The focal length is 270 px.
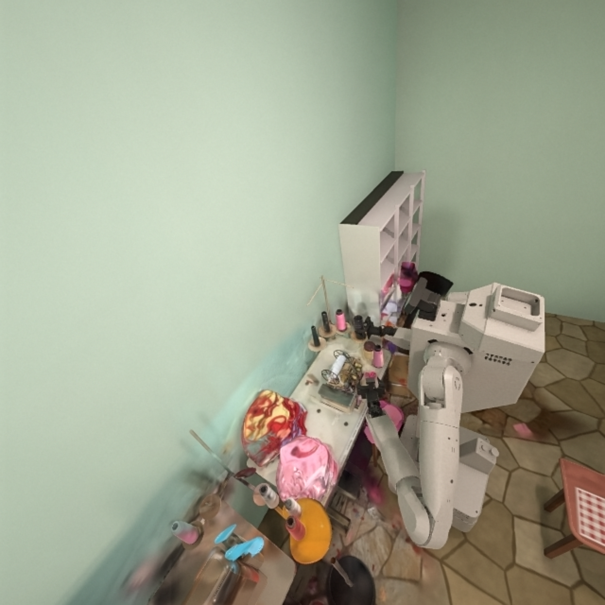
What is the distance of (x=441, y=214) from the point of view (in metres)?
2.714

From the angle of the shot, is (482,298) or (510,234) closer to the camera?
(482,298)

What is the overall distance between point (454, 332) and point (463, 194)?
83.84 inches

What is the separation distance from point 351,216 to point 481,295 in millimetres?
1241

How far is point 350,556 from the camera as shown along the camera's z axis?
166.1 centimetres

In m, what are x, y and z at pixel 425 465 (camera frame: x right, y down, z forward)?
(0.379, 0.502, 0.835)

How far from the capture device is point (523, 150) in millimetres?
2115

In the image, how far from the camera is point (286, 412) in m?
1.458

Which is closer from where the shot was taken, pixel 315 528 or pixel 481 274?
pixel 315 528

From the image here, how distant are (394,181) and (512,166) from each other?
3.009ft

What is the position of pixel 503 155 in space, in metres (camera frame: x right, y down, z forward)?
(1.625, -1.189, 2.194)

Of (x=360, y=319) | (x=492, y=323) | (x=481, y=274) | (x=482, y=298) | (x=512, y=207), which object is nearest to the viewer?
(x=492, y=323)

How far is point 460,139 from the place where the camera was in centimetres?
227.3

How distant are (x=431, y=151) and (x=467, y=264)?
1.208 m

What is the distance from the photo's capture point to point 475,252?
2778 millimetres

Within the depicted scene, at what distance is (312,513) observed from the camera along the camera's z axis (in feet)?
3.811

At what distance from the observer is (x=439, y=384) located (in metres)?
0.902
